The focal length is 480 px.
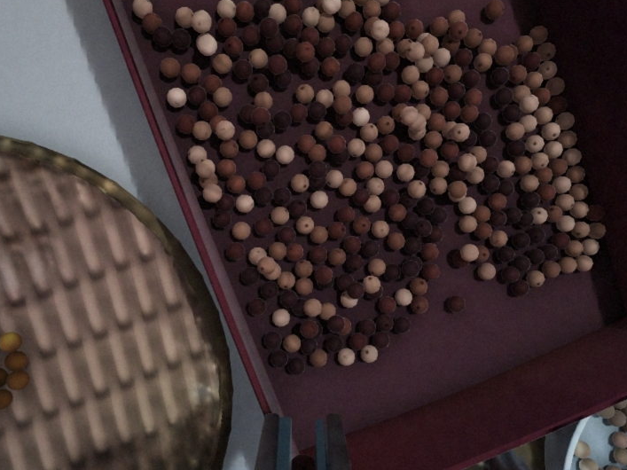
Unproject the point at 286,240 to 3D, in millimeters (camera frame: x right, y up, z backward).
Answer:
(-12, -3, -208)

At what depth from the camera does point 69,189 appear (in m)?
0.190

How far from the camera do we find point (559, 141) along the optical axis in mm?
228

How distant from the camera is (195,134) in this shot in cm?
20.1

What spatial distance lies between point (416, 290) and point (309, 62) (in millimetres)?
109

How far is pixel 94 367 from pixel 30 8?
0.150 meters

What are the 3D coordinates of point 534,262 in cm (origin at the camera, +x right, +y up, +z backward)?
(10.2, -1.3, -22.6)

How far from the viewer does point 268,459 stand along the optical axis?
11.1 centimetres

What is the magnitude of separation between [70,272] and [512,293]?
0.199m

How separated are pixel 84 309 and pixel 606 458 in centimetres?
26.5

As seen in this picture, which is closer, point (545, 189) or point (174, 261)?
point (174, 261)

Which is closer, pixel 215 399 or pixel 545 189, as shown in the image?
pixel 215 399

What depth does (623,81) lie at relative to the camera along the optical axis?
0.651 feet

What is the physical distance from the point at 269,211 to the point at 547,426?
139 mm

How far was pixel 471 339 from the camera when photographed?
231 mm

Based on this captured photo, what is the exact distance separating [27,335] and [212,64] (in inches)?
5.42

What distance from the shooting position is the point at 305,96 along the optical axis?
0.206 metres

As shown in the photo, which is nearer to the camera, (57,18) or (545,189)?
(57,18)

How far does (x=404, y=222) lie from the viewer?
216 mm

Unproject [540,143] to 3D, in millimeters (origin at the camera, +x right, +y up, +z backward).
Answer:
(102, 41, -222)

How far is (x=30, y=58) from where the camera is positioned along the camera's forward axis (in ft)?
0.647
